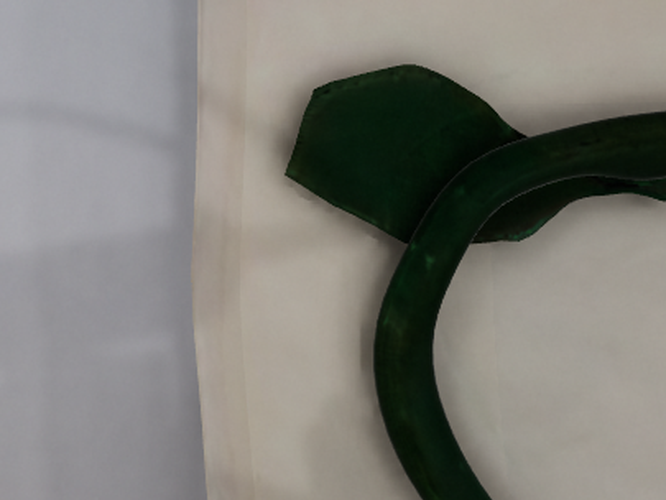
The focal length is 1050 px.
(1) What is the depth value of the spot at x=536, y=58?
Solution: Around 28.1 cm.
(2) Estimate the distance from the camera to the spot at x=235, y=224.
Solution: Approximately 25.7 cm.
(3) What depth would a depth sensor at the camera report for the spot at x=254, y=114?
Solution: Approximately 26.0 cm.
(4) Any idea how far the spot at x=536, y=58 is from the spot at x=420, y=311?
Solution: Looks like 7.7 cm.
